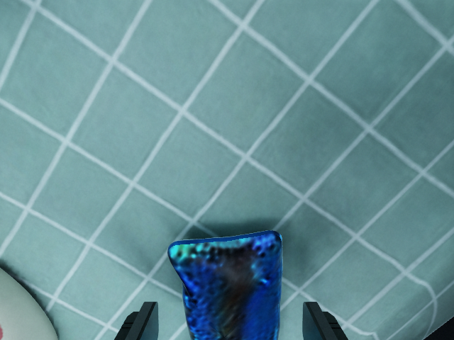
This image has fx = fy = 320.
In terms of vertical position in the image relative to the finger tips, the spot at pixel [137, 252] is further up.
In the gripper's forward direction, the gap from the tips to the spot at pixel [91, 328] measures 2.4cm.
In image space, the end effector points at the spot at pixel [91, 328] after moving down.
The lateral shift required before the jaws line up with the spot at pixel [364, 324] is 8.4cm right.
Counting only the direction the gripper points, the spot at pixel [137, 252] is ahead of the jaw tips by 1.0cm.
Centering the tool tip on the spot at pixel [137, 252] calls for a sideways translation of 5.4cm left.
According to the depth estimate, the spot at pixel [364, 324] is 20.1cm from the camera.
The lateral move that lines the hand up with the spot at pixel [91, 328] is 8.9cm left.
